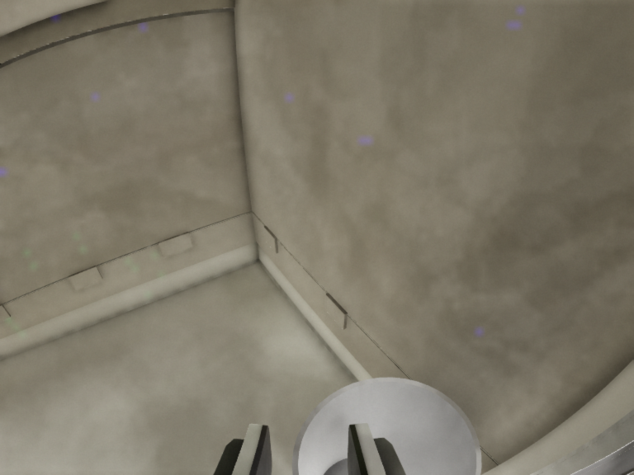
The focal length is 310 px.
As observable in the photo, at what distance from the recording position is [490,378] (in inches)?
3.96

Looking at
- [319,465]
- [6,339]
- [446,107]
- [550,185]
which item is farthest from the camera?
[6,339]

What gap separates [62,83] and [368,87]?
0.659 ft

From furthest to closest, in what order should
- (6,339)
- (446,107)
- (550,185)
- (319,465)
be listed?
1. (6,339)
2. (319,465)
3. (446,107)
4. (550,185)

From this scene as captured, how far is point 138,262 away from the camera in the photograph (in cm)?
24.3

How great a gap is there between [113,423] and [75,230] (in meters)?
0.15

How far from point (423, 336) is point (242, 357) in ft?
0.50

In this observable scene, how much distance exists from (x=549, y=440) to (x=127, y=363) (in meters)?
0.28

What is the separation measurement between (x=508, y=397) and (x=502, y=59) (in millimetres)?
117

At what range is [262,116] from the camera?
7.88 inches

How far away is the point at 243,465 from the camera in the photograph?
6.6 centimetres

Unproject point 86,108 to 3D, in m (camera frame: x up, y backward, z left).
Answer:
(0.090, -0.161, 0.161)

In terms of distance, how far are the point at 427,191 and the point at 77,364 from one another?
0.978 ft

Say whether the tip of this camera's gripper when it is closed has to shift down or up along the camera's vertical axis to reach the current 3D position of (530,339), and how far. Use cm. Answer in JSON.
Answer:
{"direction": "up", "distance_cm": 4.1}

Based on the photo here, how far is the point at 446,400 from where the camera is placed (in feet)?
0.32

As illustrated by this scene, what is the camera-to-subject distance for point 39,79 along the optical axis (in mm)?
128

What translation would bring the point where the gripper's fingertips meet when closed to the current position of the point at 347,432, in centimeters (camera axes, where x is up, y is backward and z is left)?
(-2.1, -3.6, -1.7)

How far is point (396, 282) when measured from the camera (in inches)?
5.38

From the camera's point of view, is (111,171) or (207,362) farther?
(207,362)

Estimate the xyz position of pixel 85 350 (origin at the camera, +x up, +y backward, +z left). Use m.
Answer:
(-0.102, -0.213, 0.210)

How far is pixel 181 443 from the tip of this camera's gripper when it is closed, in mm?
131

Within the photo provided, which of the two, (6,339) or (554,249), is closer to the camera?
(554,249)

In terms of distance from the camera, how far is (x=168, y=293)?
0.28m

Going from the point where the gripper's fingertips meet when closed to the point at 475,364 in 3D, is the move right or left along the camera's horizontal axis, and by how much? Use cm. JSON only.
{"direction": "right", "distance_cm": 6.6}

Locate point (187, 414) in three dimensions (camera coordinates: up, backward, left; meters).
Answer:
(-0.126, -0.182, 0.092)

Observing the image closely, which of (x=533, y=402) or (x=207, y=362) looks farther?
(x=207, y=362)

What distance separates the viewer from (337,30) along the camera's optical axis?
0.11 meters
